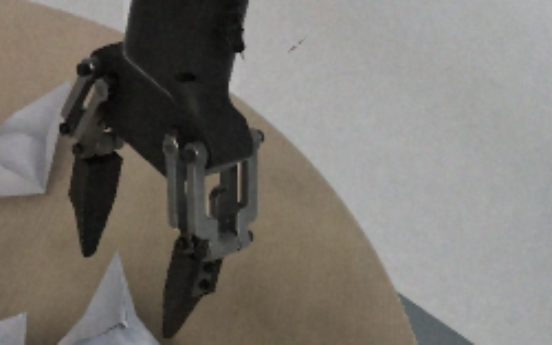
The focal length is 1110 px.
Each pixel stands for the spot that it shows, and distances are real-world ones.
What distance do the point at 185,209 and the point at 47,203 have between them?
222 mm

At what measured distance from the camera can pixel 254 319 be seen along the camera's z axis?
620mm

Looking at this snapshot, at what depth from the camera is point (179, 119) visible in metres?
0.47

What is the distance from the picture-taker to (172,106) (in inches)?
18.70

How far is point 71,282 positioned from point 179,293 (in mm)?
147

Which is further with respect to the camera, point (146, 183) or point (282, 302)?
point (146, 183)

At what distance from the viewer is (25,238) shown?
25.84 inches

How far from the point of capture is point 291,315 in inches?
24.59

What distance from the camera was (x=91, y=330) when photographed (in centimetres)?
59.3

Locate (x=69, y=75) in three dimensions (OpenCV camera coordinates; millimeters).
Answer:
(-146, -69, 779)

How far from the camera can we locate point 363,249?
0.67m

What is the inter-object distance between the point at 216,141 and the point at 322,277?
204 mm

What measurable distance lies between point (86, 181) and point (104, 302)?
0.08 meters

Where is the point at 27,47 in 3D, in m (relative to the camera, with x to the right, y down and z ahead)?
(-0.182, -0.092, 0.802)

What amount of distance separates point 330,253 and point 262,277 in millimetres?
46

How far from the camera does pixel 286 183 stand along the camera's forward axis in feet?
2.32

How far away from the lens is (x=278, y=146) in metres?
0.73

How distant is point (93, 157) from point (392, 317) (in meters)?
0.20

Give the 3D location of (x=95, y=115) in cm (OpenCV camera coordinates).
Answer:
(-8.3, -2.6, 51.0)
